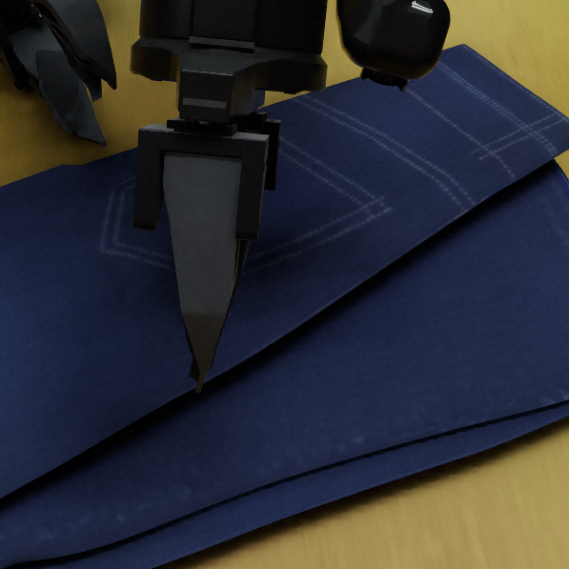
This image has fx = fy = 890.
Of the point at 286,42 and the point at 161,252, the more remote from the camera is the point at 161,252.
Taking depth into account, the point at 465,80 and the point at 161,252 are 9 inches apart.
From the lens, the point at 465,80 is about 21 inches away.
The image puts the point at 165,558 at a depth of 16 inches.
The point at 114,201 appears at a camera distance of 19 inches.
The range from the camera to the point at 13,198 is 19 inches.
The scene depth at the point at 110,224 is 18 inches.
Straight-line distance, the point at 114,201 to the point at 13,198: 2 inches.
